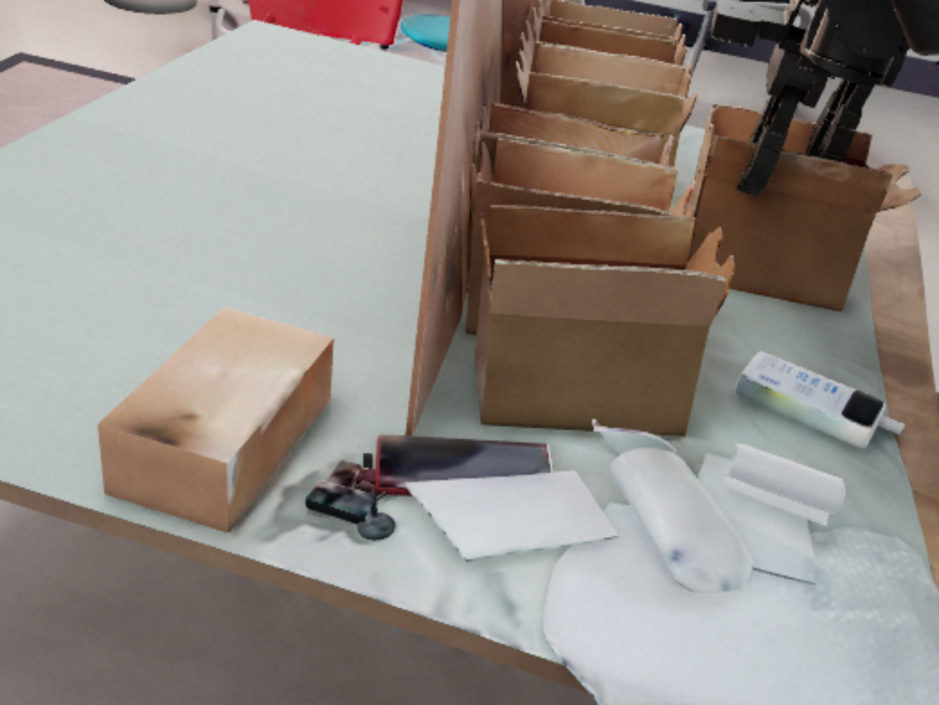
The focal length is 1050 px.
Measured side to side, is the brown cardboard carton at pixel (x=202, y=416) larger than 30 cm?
no
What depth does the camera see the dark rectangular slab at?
I'd say 97.6 cm.
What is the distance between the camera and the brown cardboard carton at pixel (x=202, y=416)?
Roughly 85.5 cm from the viewpoint.
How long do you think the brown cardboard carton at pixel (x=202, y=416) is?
Estimated 20.9 cm.
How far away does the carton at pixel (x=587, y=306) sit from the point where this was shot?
Somewhere near 95.1 cm.
